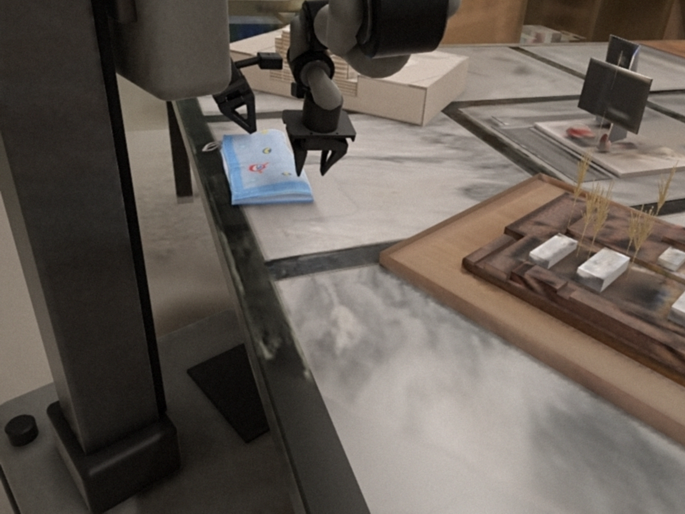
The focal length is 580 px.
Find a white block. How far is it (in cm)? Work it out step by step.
Pixel: (606, 269)
Edge pixels: (592, 257), (613, 281)
Size in the image = √((613 - 592)² + (281 - 257)²) = 32 px
Physical size ≈ 4.0 cm
Distance from the camera = focal length · physical size / size in the image = 580 · 4.0 / 32 = 72.5 cm
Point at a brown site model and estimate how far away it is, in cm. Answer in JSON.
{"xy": [632, 315], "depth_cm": 66.4}
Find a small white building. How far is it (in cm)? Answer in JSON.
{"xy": [672, 263], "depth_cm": 75.2}
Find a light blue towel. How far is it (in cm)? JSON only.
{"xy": [269, 156], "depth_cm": 103.6}
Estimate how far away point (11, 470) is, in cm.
84.1
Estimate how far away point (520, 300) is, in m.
0.731
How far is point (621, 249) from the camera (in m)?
0.792
